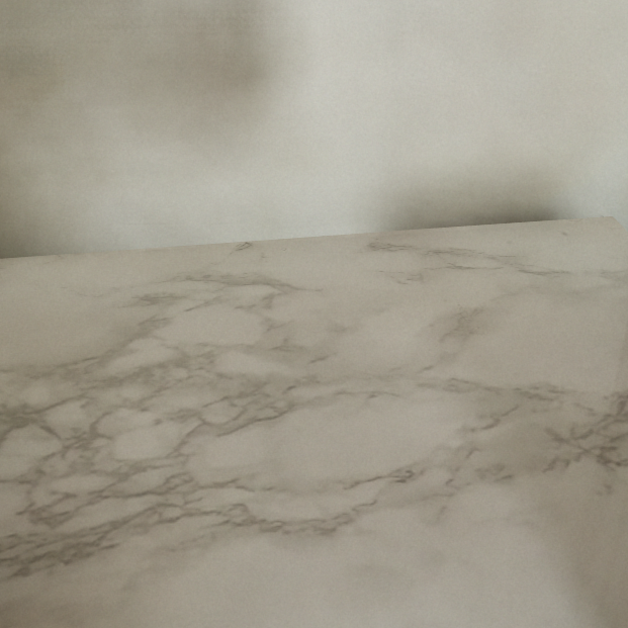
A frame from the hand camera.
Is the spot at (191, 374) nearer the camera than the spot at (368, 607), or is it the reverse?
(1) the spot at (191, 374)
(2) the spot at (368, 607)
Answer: (2)
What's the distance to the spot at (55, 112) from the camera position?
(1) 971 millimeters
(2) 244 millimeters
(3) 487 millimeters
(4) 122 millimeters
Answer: (3)
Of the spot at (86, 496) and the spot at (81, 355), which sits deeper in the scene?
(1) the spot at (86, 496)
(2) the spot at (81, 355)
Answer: (2)
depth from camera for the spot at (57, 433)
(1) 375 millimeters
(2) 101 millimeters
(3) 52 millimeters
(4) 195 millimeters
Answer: (1)
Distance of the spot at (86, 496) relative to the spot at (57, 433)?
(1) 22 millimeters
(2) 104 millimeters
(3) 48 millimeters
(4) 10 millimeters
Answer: (3)
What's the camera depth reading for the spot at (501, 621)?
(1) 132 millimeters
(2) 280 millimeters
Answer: (2)
